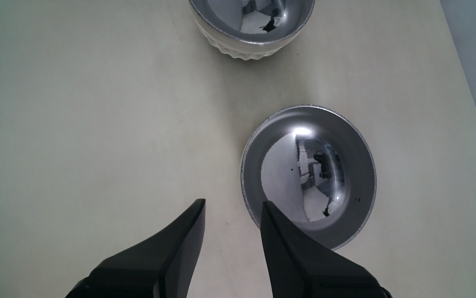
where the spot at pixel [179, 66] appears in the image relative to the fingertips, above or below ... above
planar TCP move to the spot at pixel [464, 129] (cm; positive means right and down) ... [+37.5, -2.5]
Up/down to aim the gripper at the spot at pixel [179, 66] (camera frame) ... up
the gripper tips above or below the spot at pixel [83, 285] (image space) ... above
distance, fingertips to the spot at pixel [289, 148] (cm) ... 12.9
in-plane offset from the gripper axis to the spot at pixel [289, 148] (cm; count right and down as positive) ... [+6.9, -1.3]
